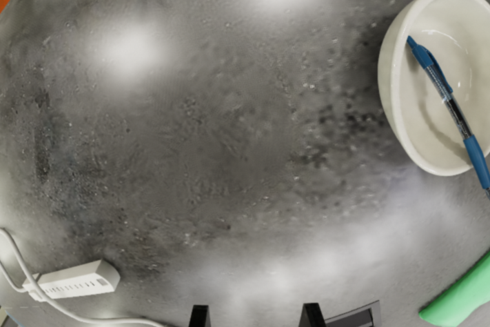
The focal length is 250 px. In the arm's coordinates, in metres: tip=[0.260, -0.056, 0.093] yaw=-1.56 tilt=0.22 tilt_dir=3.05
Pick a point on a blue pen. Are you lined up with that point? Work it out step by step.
Blue pen: at (445, 89)
Where the gripper would land: (252, 187)
Offset right in the picture ≈ 0.138 m
Offset up in the picture ≈ 0.106 m
Picture right, in the arm's axes = (cos(yaw), sin(yaw)) = (cos(-1.56), sin(-1.56)) = (0.011, -1.000)
Picture up, in the arm's axes = (-sin(yaw), cos(yaw)) = (1.000, 0.011)
Move = offset right · picture right + offset up · picture up = 0.138 · (0.011, -1.000) + 0.106 · (1.000, 0.011) = (0.108, -0.137) m
New position = tip + move = (0.260, -0.056) + (0.108, -0.137) = (0.368, -0.193) m
Distance to move = √(0.108² + (-0.137)²) = 0.174 m
Lined up (within 0.02 m)? 0.174 ≥ 0.02, so no
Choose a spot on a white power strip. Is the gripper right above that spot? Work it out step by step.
White power strip: at (109, 279)
Where the gripper would land: (252, 187)
Offset right in the picture ≈ -0.172 m
Offset up in the picture ≈ -0.125 m
Picture right, in the arm's axes = (cos(yaw), sin(yaw)) = (cos(-1.56), sin(-1.56)) = (0.011, -1.000)
Picture up, in the arm's axes = (-sin(yaw), cos(yaw)) = (1.000, 0.011)
Move = offset right · picture right + offset up · picture up = -0.172 · (0.011, -1.000) + (-0.125) · (1.000, 0.011) = (-0.127, 0.171) m
New position = tip + move = (0.260, -0.056) + (-0.127, 0.171) = (0.133, 0.115) m
Distance to move = √((-0.127)² + 0.171²) = 0.213 m
Lined up (within 0.02 m)? 0.213 ≥ 0.02, so no
